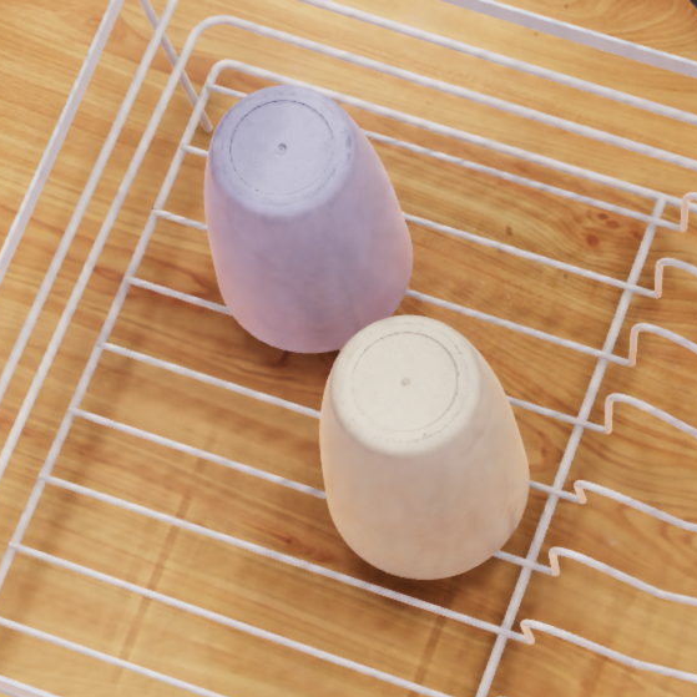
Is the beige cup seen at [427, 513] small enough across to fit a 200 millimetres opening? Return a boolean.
True
